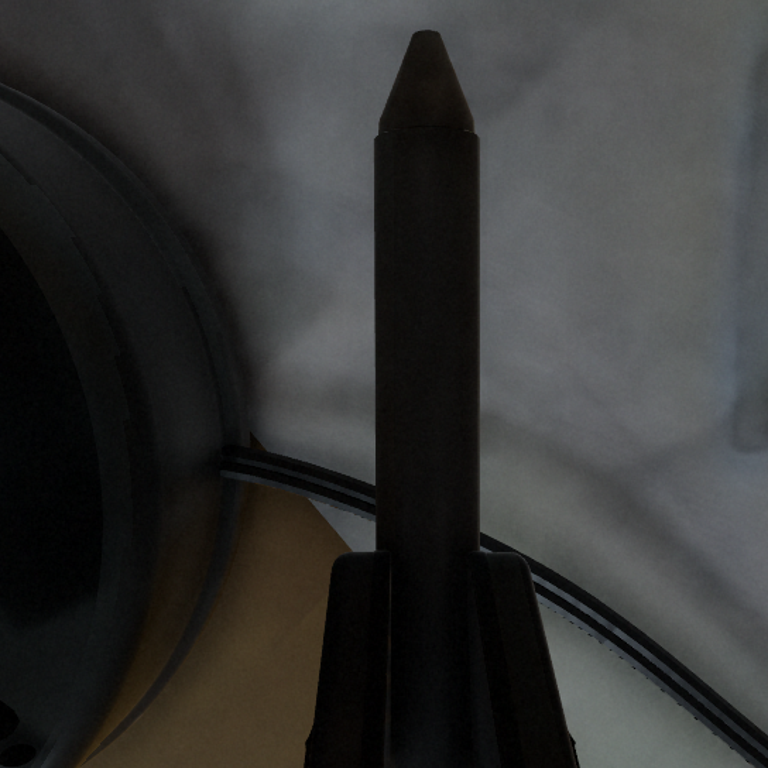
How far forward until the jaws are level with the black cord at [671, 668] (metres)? 0.040 metres
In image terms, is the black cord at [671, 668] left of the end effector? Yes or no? No
